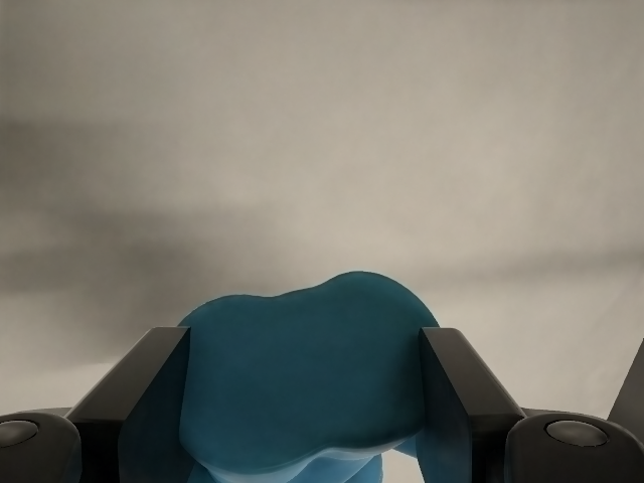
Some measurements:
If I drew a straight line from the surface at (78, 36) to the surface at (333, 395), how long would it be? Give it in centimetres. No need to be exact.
~13 centimetres

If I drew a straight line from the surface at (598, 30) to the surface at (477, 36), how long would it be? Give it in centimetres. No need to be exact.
~5 centimetres

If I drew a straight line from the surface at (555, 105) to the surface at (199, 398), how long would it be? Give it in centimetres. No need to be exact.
~20 centimetres

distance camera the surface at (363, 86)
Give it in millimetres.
~208 millimetres

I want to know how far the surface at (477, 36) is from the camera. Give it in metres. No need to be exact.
~0.21 metres

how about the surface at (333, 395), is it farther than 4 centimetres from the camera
Yes

